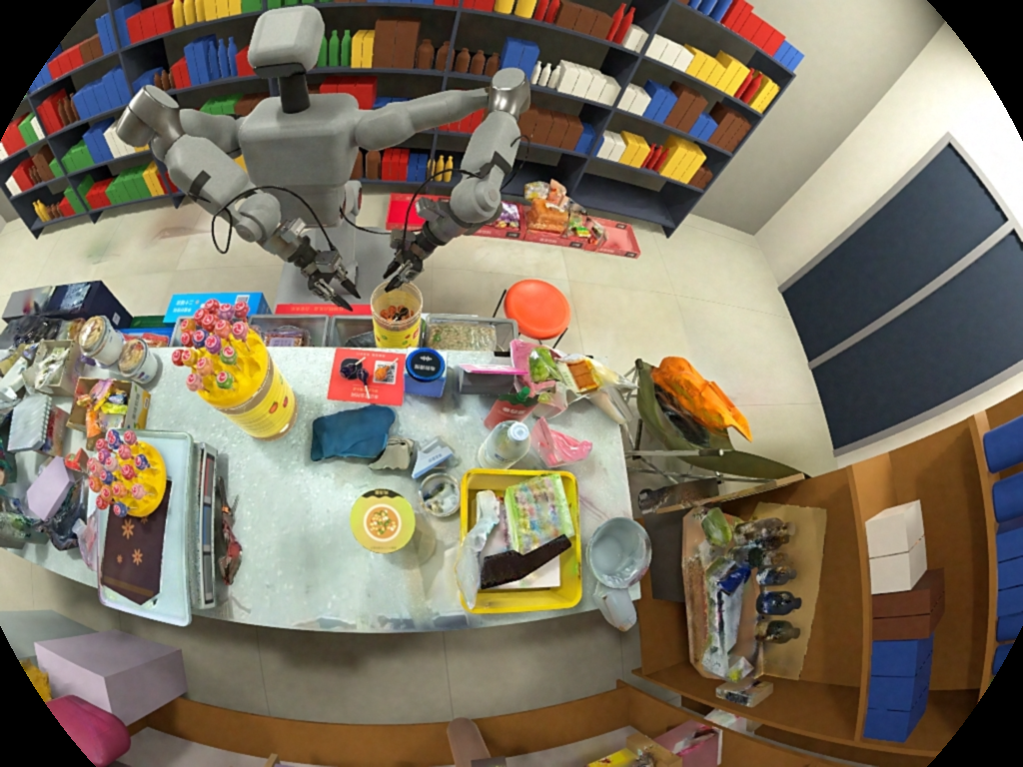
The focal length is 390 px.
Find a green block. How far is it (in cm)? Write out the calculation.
Pixel: (540, 523)
Edges: (507, 521), (567, 505)
Size in the image = √((567 − 507)² + (521 − 505)²) = 62 px
Real size ≈ 10.5 cm
Distance = focal length × real size ÷ size in the image = 390 × 10.5 ÷ 62 = 66.0 cm
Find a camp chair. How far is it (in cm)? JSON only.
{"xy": [695, 428], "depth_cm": 158.6}
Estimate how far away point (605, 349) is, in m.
2.100
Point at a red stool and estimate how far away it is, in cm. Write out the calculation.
Pixel: (546, 303)
Edges: (501, 295), (568, 324)
Size in the image = √((568 − 501)² + (324 − 295)²) = 73 px
Real size ≈ 31.1 cm
Distance = focal length × real size ÷ size in the image = 390 × 31.1 ÷ 73 = 166.2 cm
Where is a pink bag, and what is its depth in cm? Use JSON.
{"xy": [548, 443], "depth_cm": 72.1}
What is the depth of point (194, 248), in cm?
169.6
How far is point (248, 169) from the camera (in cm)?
73.5
